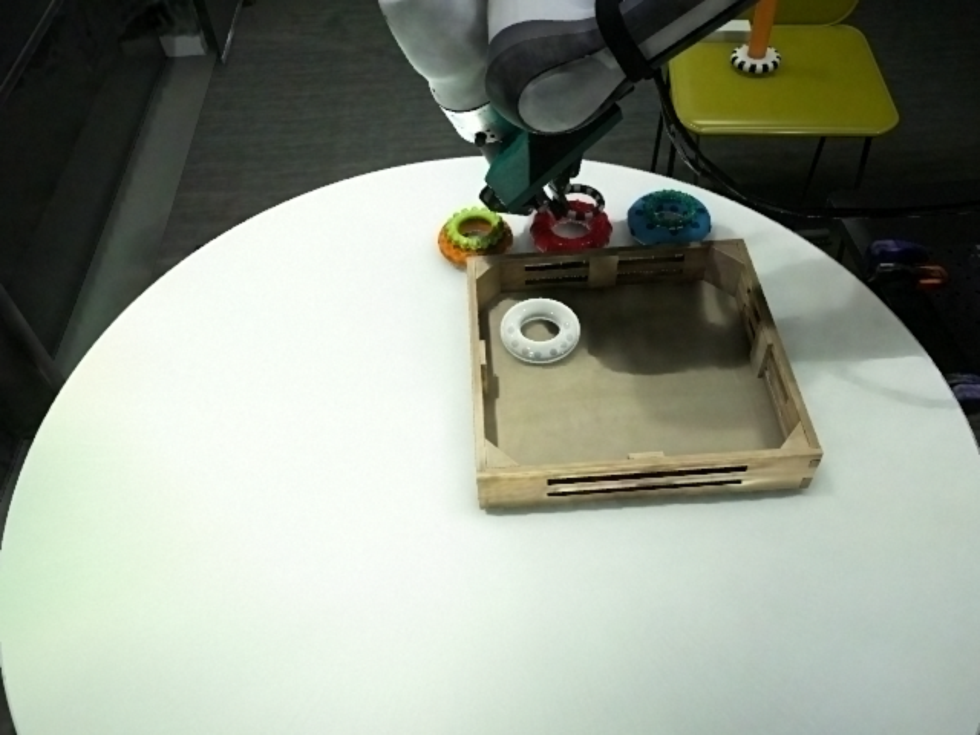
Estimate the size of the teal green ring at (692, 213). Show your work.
Physical size ≈ 6.3 cm
Edge pixels: (643, 209), (697, 209)
Size in pixels = 697 − 643 = 54 px
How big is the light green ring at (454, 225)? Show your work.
Physical size ≈ 6.7 cm
Edge pixels: (445, 228), (503, 228)
Size in pixels = 503 − 445 = 58 px
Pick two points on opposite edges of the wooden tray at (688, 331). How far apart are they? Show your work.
Physical size ≈ 30.0 cm
Edge pixels: (471, 383), (788, 362)
Size in pixels = √((788 − 471)² + (383 − 362)²) = 318 px
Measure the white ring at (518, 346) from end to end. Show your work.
Physical size ≈ 8.2 cm
Edge pixels: (501, 330), (580, 330)
Size in pixels = 580 − 501 = 79 px
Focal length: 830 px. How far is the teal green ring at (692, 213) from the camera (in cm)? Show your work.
Depth = focal length × physical size / size in pixels = 830 × 6.3 / 54 = 96.8 cm
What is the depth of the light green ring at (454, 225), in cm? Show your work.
Depth = focal length × physical size / size in pixels = 830 × 6.7 / 58 = 95.9 cm
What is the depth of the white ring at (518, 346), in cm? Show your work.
Depth = focal length × physical size / size in pixels = 830 × 8.2 / 79 = 86.2 cm
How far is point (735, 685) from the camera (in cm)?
64.8
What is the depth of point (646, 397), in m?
0.831
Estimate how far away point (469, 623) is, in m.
0.690
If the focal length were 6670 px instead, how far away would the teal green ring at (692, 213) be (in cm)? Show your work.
Depth = focal length × physical size / size in pixels = 6670 × 6.3 / 54 = 778.2 cm
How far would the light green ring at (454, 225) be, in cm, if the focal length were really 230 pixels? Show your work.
Depth = focal length × physical size / size in pixels = 230 × 6.7 / 58 = 26.6 cm
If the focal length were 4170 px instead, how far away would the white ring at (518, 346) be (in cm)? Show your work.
Depth = focal length × physical size / size in pixels = 4170 × 8.2 / 79 = 432.8 cm
